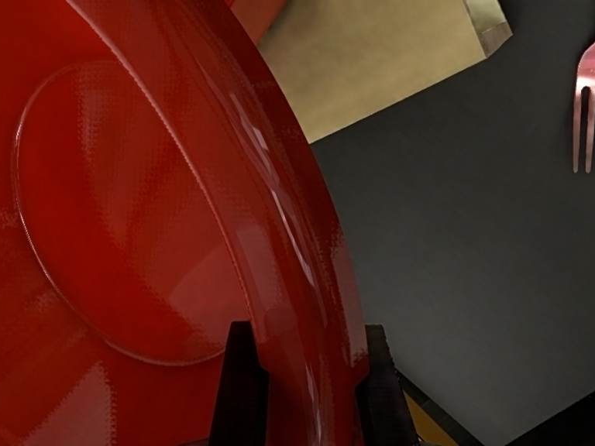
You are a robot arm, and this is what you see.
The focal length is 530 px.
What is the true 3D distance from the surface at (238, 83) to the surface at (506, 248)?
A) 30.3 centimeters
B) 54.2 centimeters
A) 30.3 centimeters
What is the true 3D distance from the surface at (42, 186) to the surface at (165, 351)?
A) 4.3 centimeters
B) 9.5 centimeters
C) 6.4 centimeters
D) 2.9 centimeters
C) 6.4 centimeters
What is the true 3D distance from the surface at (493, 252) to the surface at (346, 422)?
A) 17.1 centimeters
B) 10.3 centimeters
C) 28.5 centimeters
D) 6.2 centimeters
C) 28.5 centimeters
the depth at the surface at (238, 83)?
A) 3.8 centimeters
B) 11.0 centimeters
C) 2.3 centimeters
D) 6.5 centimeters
D) 6.5 centimeters
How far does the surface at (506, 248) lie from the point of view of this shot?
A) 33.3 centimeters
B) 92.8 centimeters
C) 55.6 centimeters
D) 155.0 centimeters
A) 33.3 centimeters
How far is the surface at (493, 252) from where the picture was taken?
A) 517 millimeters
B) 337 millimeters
B) 337 millimeters
